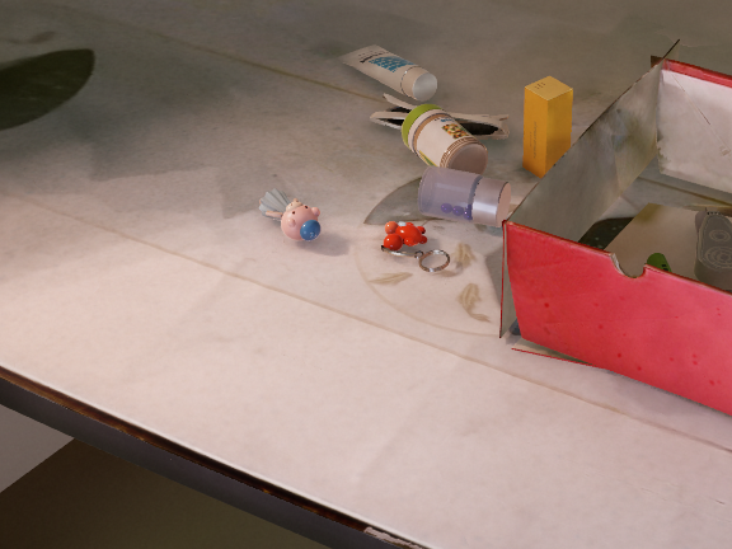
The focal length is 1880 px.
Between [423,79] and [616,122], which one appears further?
[423,79]

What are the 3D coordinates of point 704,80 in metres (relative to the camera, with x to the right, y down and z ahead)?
(0.271, -0.155, 1.500)

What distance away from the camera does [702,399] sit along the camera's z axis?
4.360 feet

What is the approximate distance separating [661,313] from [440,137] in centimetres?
32.0

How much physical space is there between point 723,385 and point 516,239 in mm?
178

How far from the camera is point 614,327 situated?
133.6cm

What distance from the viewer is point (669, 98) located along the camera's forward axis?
5.012ft

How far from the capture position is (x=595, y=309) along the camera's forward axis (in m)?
1.34

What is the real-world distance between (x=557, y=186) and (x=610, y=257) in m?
0.12

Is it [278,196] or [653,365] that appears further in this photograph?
[278,196]

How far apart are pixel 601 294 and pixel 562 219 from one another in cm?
13.2

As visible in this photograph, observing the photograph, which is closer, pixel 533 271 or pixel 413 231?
pixel 533 271

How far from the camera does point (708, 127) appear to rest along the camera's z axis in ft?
4.99

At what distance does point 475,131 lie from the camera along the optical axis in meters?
1.63

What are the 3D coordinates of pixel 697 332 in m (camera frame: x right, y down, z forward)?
(0.229, 0.040, 1.298)

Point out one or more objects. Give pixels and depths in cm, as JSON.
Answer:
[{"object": "translucent jar", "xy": [453, 188], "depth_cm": 149.9}, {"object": "grey correction tape", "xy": [718, 245], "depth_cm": 142.6}, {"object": "small yellow carton", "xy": [554, 97], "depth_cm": 152.7}]

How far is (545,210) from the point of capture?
55.29 inches

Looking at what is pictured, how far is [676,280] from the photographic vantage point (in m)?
1.28
